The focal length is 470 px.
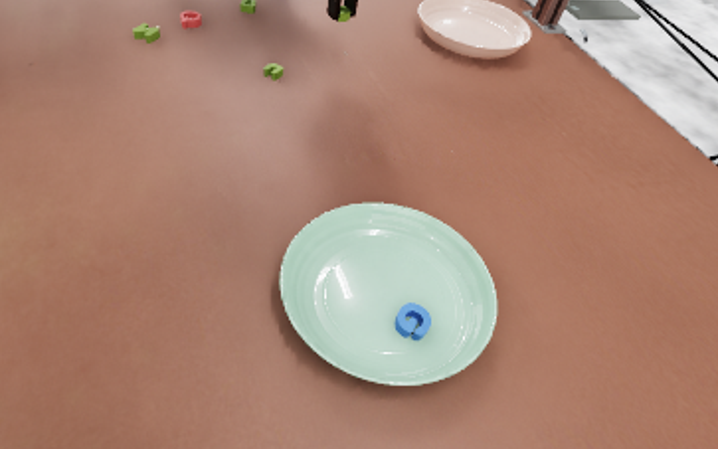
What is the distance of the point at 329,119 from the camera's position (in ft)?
2.10

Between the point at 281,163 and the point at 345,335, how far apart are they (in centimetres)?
24.1

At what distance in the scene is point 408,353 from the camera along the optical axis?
414 mm

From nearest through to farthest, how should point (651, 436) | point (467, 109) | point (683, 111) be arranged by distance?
1. point (651, 436)
2. point (467, 109)
3. point (683, 111)

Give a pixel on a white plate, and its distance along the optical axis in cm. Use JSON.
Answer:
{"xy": [503, 28], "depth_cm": 89.8}

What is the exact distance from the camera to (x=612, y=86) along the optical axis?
2.687 feet

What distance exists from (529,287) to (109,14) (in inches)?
28.90

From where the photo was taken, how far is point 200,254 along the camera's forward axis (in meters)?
0.46

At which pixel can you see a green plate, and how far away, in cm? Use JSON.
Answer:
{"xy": [378, 258], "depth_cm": 48.1}

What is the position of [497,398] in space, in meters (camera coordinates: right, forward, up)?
(0.118, 0.402, -0.150)

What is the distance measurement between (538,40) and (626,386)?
0.68 m

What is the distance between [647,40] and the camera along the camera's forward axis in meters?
0.99

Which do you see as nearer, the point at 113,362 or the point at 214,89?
the point at 113,362

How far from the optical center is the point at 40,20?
702 millimetres

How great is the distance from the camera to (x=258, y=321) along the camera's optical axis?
41.8 cm

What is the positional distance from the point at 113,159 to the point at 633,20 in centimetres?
107.3

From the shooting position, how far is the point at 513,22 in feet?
2.92

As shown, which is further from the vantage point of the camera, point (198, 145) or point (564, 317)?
point (198, 145)

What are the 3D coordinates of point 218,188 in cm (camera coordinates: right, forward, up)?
(-15.6, 52.2, 3.8)
